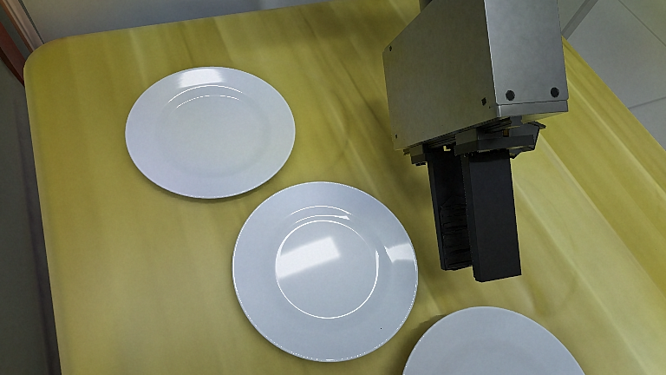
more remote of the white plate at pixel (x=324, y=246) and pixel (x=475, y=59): white plate at pixel (x=324, y=246)
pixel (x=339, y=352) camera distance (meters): 0.296
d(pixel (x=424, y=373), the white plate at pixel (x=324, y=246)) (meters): 0.118
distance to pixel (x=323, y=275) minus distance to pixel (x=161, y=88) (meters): -0.057
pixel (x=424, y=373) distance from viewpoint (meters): 0.281
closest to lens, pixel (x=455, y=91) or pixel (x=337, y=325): pixel (x=455, y=91)
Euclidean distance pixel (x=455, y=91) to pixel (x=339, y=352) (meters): 0.190
